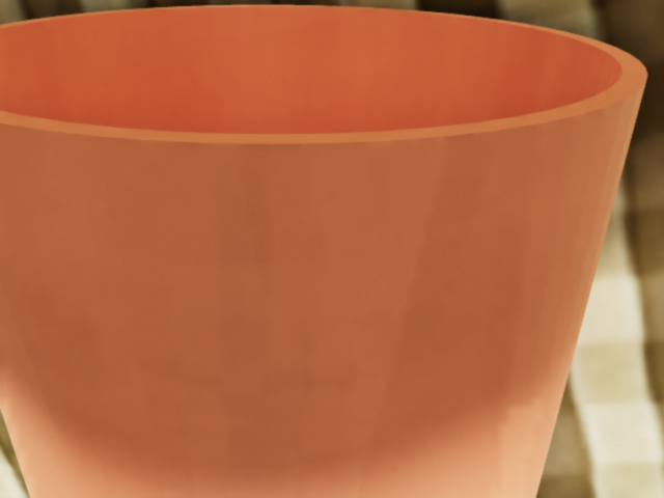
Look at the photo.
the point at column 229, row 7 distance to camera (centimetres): 9.7
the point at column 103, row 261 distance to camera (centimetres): 4.5
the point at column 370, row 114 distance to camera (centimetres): 10.0
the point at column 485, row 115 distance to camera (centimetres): 9.0
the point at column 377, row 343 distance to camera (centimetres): 4.8
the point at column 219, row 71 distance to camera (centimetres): 9.9
